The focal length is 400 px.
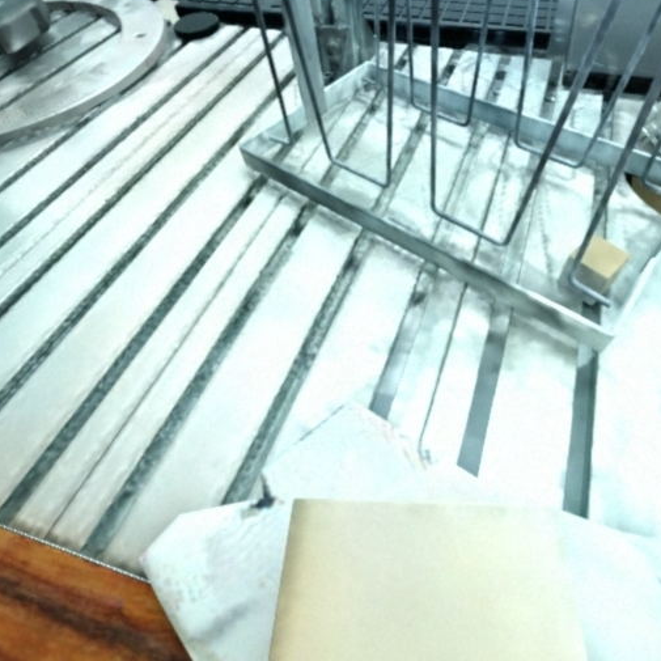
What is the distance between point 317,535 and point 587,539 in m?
0.096

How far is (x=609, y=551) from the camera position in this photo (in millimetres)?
113

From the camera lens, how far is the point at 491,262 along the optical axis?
197mm

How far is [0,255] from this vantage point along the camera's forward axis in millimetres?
258

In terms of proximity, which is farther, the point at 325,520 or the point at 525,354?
the point at 525,354

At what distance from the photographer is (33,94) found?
1.203 ft

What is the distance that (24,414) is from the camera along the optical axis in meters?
0.195

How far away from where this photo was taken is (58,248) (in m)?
0.256

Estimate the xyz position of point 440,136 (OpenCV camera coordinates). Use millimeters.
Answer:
(77, -129, 262)

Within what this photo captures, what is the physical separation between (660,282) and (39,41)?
55.2 centimetres

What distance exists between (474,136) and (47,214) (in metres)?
0.278

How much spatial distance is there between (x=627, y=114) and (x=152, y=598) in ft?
1.205

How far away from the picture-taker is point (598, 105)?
0.841 feet

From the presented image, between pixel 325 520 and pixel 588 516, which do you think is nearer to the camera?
pixel 325 520

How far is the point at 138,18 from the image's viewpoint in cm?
40.6

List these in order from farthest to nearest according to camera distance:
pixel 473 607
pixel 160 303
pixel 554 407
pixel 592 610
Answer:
1. pixel 160 303
2. pixel 554 407
3. pixel 592 610
4. pixel 473 607

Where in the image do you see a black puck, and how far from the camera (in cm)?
(200,22), 39.4 cm

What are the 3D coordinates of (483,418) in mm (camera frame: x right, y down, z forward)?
(68, 39, 165)
